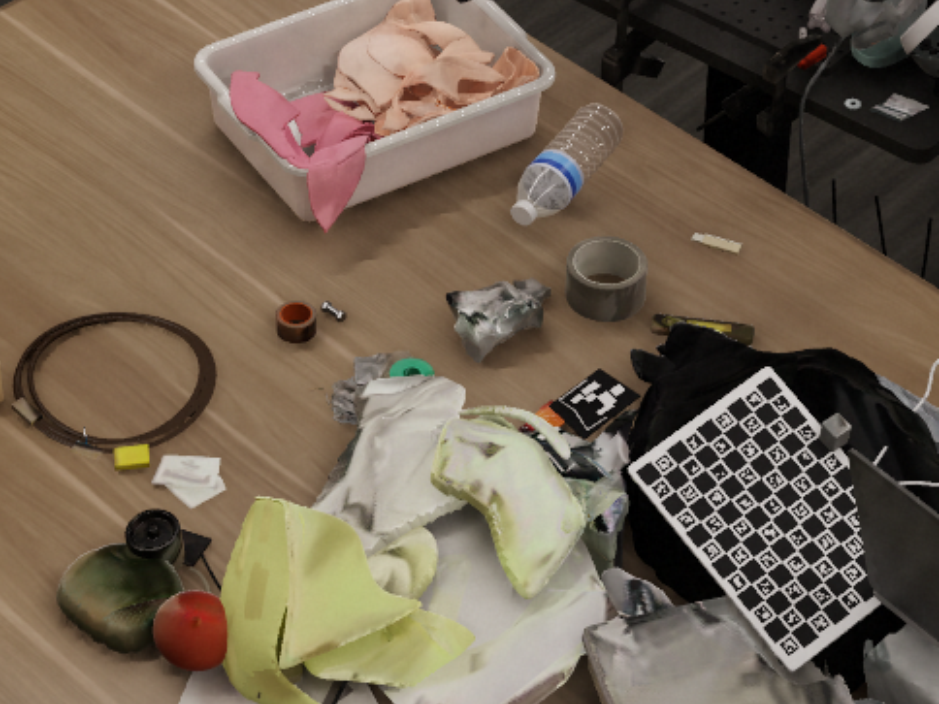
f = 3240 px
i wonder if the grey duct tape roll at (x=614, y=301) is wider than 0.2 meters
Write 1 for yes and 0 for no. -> 0
